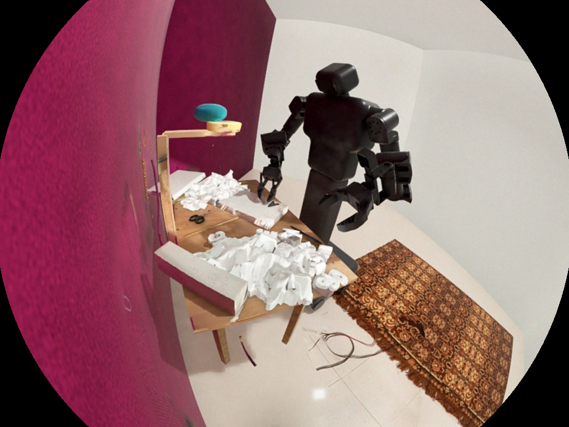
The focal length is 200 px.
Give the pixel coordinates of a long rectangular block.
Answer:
(209, 287)

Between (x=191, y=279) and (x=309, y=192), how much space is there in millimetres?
736

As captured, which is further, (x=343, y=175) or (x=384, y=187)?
(x=343, y=175)

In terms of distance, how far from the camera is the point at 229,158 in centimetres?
238.7

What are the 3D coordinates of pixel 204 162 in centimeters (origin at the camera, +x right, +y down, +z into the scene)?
(-78.8, -49.9, 180.8)

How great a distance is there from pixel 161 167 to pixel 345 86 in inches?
28.55

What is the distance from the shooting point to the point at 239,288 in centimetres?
41.8

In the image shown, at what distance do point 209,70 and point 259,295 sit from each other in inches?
70.83

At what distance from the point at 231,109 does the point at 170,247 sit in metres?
2.039

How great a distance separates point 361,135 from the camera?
70.2 cm

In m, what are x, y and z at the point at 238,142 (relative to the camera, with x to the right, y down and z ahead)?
(-0.617, -0.954, 2.526)

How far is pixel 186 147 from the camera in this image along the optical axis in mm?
1448

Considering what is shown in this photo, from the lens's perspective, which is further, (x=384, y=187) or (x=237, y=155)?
(x=237, y=155)

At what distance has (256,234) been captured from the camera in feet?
2.049

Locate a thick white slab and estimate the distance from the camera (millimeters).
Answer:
[178, 187], 816 millimeters

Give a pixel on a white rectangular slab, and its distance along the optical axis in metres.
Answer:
[256, 214], 0.779 metres

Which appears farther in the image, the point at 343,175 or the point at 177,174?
the point at 177,174

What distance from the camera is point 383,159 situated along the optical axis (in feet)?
1.818

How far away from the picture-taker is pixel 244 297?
1.475 ft

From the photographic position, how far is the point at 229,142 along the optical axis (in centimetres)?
225.1
